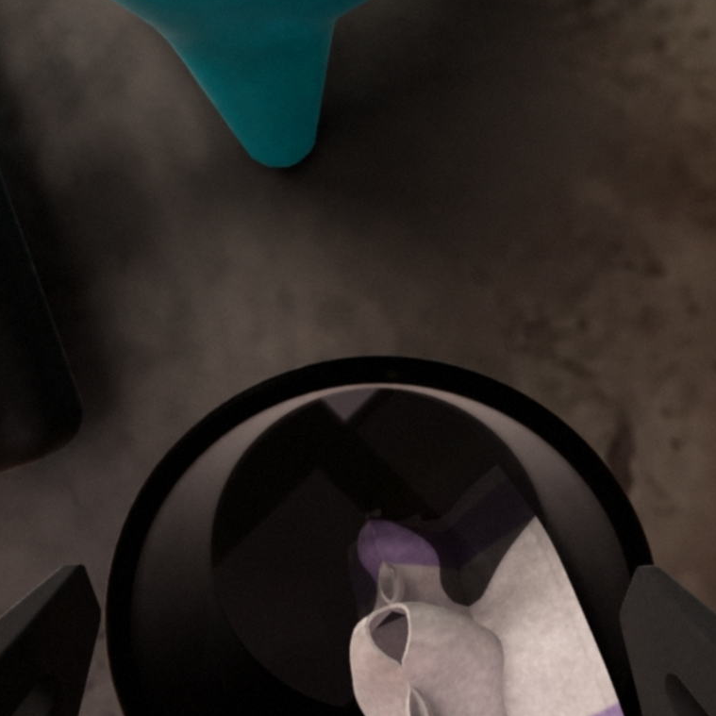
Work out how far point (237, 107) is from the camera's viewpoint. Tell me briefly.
From the viewpoint of this photo, point (237, 107) is 0.301m away.

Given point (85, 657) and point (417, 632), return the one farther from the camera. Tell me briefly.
For point (85, 657) versus point (417, 632), the deeper object is point (417, 632).

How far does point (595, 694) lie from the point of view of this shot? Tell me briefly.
Point (595, 694) is at a depth of 0.279m.

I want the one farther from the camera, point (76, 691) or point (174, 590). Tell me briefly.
Comparing point (76, 691) with point (174, 590), the object at greater depth is point (174, 590).

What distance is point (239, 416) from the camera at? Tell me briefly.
The z-distance from the camera to point (239, 416) is 0.258m.

